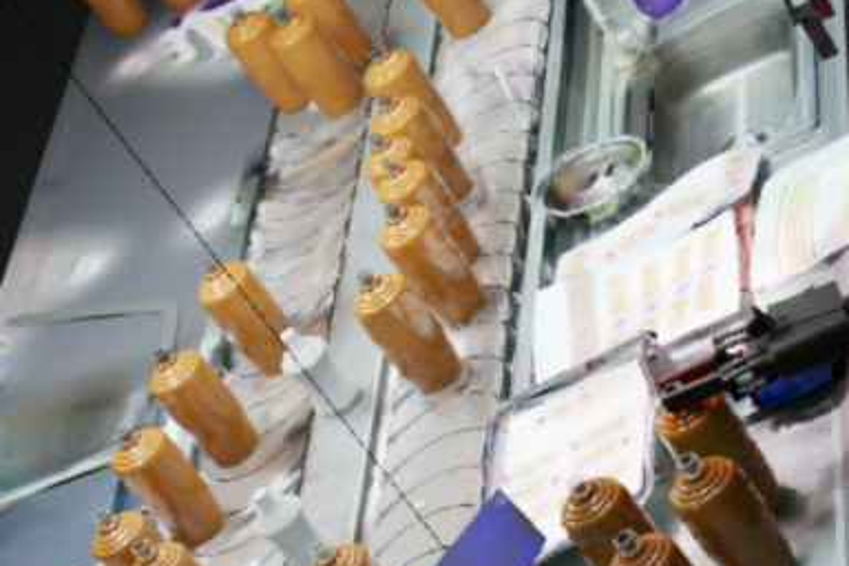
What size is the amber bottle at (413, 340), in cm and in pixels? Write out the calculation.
Physical size ≈ 19.5 cm
Opposite edges: (359, 272), (449, 384)
Apparent size = √((449 - 359)² + (384 - 272)²) = 144 px
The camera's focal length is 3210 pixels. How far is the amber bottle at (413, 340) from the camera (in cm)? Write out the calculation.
Depth = focal length · physical size / apparent size = 3210 · 19.5 / 144 = 434.7 cm
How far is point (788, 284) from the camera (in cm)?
405.0
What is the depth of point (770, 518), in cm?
356.8
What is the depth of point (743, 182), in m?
4.24
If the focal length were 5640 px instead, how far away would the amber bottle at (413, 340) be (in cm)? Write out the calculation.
Depth = focal length · physical size / apparent size = 5640 · 19.5 / 144 = 763.8 cm
